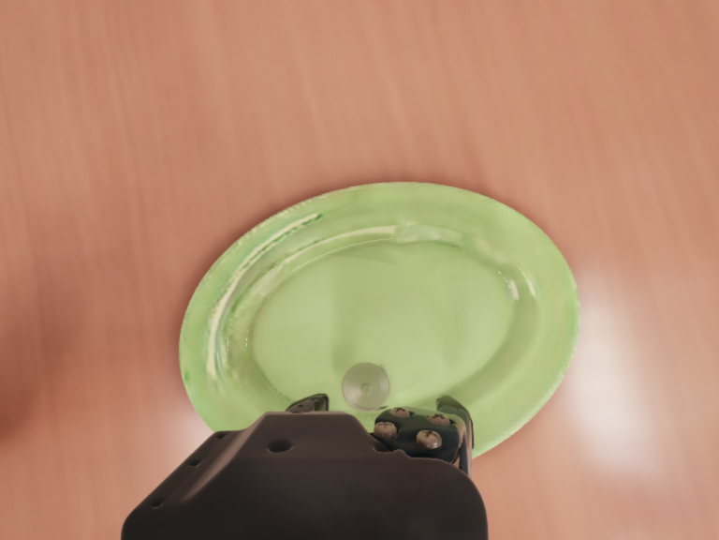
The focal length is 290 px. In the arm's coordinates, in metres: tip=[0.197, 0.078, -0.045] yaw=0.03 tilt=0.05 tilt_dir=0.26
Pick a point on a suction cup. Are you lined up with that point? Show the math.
Suction cup: at (370, 379)
Where the gripper would land: (355, 391)
Gap right in the picture ≈ 0.009 m
Gap up in the picture ≈ 0.007 m
Picture right, in the arm's axes = (cos(yaw), sin(yaw)) = (cos(0.03), sin(0.03)) = (1.000, 0.030)
Picture up, in the arm's axes = (-sin(yaw), cos(yaw)) = (-0.030, 1.000)
Move = gap right × picture right + gap up × picture up = 0.009 × (1.000, 0.030) + 0.007 × (-0.030, 1.000) = (0.009, 0.007) m
Target = tip + move = (0.197, 0.078) + (0.009, 0.007) = (0.206, 0.085) m
Length of the move = √(0.009² + 0.007²) = 0.011 m
Lined up (within 0.02 m)? 0.011 < 0.02, so yes
